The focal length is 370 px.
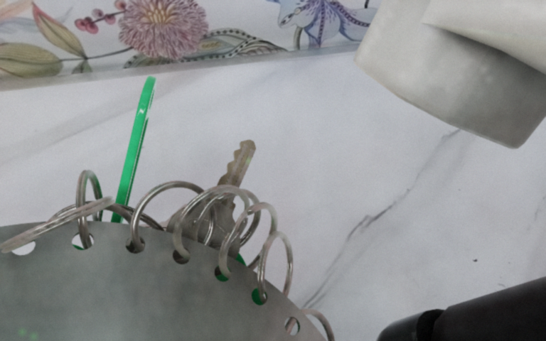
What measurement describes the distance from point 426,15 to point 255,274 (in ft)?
0.220

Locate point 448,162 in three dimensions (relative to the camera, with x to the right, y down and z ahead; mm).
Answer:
(161, -7, 343)

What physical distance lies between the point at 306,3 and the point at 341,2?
0.045 m

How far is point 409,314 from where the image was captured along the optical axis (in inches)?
9.83

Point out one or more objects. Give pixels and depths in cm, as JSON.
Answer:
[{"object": "green key tag", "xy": [126, 171], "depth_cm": 8.9}]

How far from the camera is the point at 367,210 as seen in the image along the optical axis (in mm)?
300

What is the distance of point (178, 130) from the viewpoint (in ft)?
1.110

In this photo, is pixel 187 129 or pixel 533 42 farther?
pixel 187 129

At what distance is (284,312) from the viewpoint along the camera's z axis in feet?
0.298

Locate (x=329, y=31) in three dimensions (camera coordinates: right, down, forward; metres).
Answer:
(0.070, -0.172, 0.464)

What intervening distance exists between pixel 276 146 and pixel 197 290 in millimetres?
257

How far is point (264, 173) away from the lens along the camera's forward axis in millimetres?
315

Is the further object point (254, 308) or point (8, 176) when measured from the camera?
point (8, 176)

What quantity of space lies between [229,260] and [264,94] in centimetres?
30.6

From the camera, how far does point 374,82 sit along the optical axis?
16.17 inches

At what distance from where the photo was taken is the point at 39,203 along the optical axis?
0.278 meters

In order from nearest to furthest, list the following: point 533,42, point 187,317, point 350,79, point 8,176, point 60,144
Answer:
point 533,42 → point 187,317 → point 8,176 → point 60,144 → point 350,79

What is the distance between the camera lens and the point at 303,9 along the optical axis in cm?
42.9
